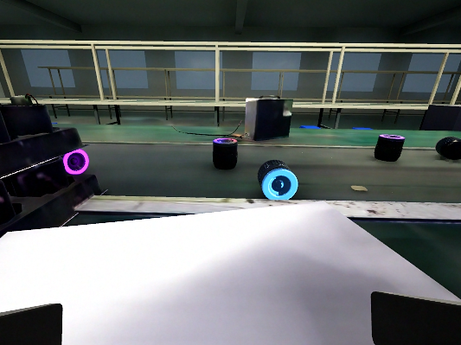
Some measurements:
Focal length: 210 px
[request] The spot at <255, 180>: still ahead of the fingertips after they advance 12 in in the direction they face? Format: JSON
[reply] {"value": true}
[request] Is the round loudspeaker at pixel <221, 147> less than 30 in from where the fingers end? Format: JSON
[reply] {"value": true}
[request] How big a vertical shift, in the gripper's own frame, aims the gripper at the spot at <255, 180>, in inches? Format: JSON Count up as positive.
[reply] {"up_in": 1.7}
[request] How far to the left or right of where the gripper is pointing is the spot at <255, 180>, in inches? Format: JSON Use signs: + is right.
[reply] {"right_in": 2.6}
